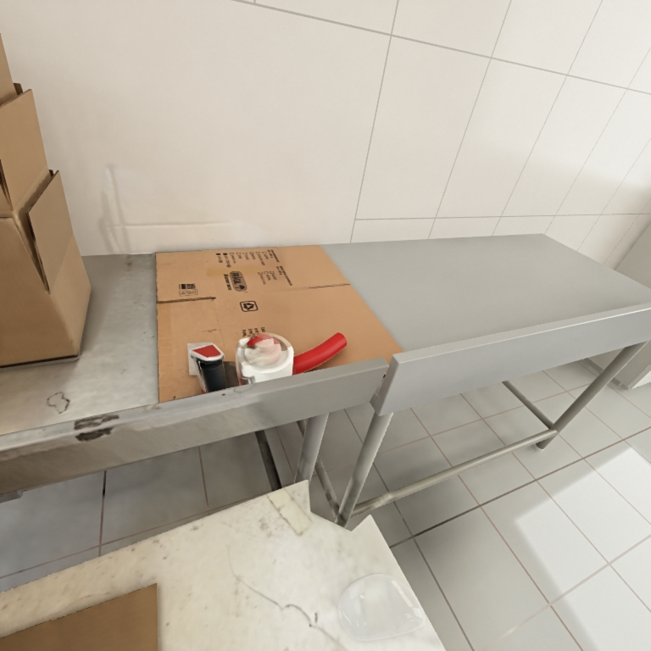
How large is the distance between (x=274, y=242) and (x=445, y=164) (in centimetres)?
60.0

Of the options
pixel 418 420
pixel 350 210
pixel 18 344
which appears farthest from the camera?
pixel 418 420

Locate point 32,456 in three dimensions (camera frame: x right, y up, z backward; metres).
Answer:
(-0.324, -0.145, -0.371)

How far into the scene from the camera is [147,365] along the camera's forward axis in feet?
1.93

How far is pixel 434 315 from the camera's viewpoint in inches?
33.09

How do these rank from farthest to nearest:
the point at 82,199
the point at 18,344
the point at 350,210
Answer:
the point at 350,210
the point at 82,199
the point at 18,344

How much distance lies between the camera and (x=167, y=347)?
24.29 inches

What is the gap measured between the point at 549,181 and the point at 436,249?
0.57 meters

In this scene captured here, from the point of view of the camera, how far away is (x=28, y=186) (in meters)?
0.48

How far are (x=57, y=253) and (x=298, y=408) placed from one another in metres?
0.47

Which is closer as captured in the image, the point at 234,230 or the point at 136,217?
the point at 136,217

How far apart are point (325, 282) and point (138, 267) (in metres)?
0.46

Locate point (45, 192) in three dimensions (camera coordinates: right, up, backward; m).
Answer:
(-0.425, 0.201, -0.509)

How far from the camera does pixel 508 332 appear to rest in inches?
25.17

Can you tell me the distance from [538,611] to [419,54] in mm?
1667

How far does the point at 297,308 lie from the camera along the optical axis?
2.523 feet

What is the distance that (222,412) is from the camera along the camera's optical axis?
448 mm

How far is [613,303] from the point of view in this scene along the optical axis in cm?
103.5

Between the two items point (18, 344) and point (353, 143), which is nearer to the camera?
point (18, 344)

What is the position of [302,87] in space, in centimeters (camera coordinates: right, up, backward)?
(-5.5, 55.9, -79.0)

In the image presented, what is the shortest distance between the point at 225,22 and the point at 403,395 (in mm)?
807

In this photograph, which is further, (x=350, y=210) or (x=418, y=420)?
(x=418, y=420)

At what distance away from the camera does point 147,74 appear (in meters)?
0.67
